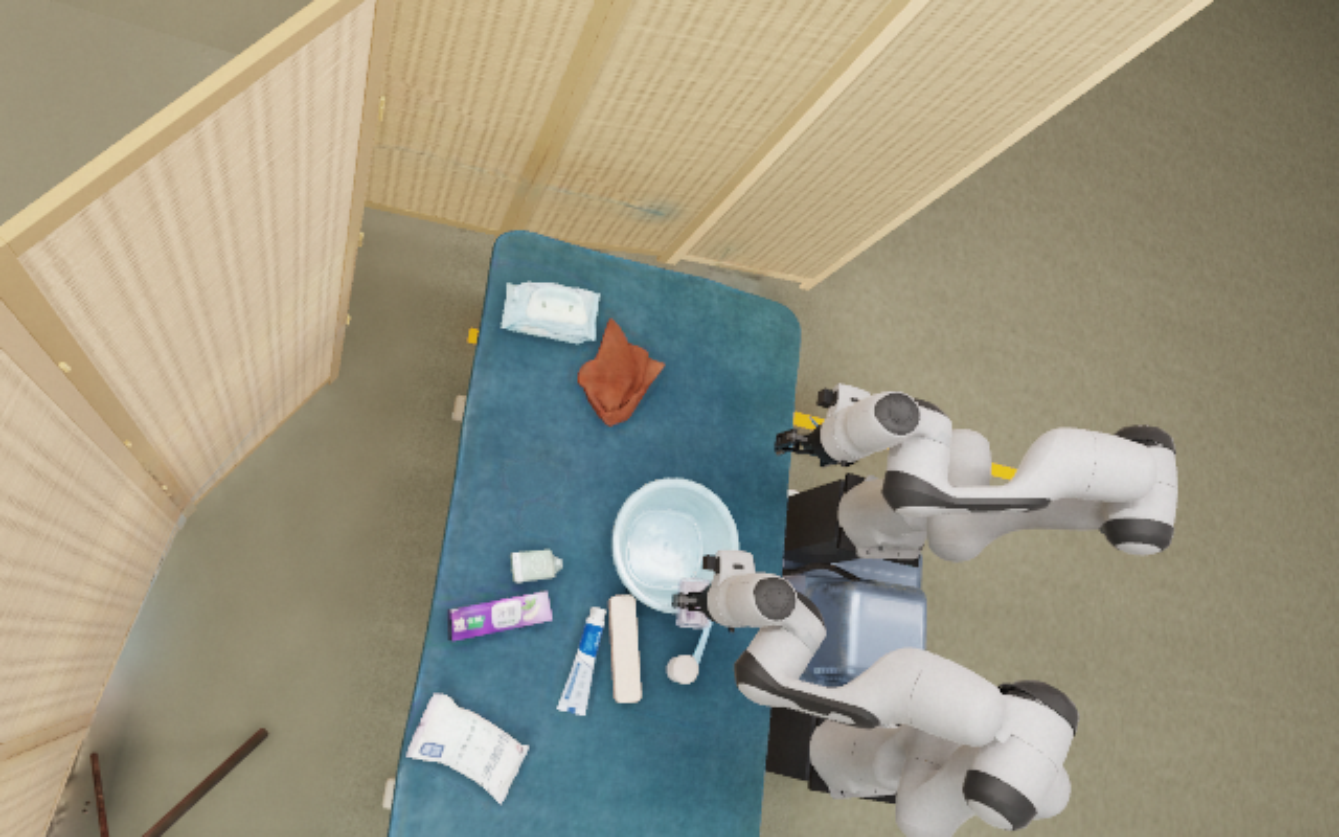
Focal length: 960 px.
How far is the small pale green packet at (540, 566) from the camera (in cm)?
193.8
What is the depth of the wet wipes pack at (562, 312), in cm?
193.0
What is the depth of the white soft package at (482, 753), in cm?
174.4
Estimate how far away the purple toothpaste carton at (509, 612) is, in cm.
177.1
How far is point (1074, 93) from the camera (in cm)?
205.0
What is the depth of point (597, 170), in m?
2.402
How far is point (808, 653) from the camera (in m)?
1.570
